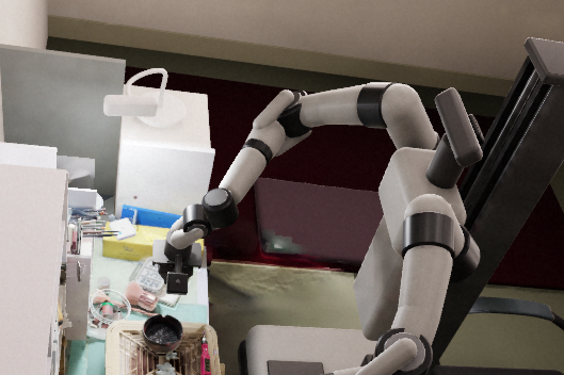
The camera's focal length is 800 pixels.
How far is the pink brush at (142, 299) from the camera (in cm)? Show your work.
True span: about 7.9 cm
Opposite edges: (125, 287), (154, 307)
Apparent span = sqrt((154 - 125)^2 + (307 - 287)^2) = 35 px
Depth = focal length * true span / apparent span = 800 * 7.9 / 35 = 180.6 cm
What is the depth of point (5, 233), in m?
1.238
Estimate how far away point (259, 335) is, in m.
2.119
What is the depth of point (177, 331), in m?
1.714
